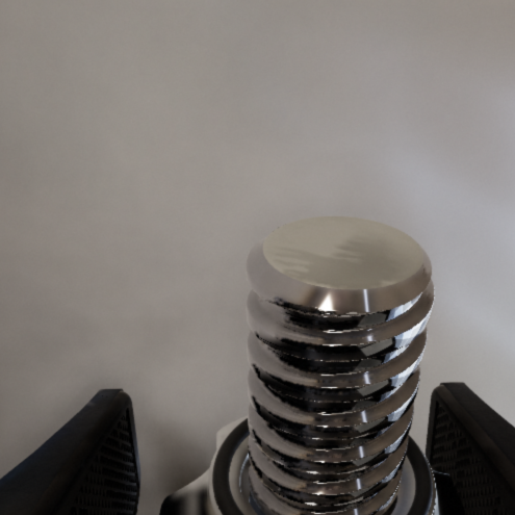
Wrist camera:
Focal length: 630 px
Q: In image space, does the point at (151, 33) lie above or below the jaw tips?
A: above
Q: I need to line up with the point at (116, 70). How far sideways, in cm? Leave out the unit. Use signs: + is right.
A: -2.6
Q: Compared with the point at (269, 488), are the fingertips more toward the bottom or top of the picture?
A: top
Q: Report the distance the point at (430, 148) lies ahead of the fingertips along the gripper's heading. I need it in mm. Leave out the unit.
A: 41
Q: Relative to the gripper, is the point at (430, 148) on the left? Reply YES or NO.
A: NO
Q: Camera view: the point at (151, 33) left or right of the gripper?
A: left
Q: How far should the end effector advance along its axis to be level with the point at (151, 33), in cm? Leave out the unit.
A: 0.9
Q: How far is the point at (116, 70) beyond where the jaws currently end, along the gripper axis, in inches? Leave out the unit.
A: 0.3
